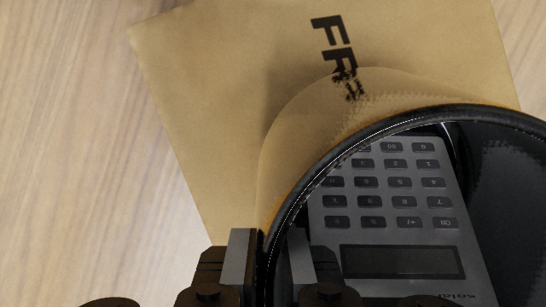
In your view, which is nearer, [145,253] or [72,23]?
[72,23]

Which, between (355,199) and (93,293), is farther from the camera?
(93,293)

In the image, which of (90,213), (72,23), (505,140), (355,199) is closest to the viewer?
(505,140)

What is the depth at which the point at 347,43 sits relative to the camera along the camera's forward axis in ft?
0.841

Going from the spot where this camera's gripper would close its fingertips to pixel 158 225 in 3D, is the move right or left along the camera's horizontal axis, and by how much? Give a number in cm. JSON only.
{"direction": "left", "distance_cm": 6.9}

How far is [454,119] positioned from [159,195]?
10.10 inches

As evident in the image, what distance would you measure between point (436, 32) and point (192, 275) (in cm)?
21.0

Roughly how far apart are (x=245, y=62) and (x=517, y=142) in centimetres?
12.4

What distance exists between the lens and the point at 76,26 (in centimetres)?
34.1

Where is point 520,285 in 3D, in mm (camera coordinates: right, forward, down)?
(78, 187, 41)

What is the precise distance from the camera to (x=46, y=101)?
0.349 meters

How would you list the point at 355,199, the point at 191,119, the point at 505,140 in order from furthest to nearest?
the point at 191,119 > the point at 355,199 > the point at 505,140

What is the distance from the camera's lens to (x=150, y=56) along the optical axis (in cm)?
25.8

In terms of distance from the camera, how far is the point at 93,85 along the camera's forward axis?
34.7cm

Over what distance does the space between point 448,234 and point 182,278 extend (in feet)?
0.704

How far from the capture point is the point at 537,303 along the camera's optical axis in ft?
0.578

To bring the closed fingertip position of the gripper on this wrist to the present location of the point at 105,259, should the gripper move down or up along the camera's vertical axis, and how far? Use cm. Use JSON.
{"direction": "down", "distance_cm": 3.5}

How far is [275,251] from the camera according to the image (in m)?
0.136

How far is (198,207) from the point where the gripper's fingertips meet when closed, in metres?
0.124

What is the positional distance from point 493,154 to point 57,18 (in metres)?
0.251

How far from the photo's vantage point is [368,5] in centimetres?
25.4

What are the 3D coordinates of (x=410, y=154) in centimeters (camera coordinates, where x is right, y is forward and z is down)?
(5.2, 22.5, 0.0)

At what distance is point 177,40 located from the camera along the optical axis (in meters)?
0.257

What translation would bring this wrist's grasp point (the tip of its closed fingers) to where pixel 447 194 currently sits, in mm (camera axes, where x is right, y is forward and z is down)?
(63, 57, -16)

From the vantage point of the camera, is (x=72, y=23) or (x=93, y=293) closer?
(x=72, y=23)

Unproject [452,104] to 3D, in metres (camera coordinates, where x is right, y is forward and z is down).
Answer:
(0.039, 0.130, -0.011)

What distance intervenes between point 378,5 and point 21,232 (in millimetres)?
252
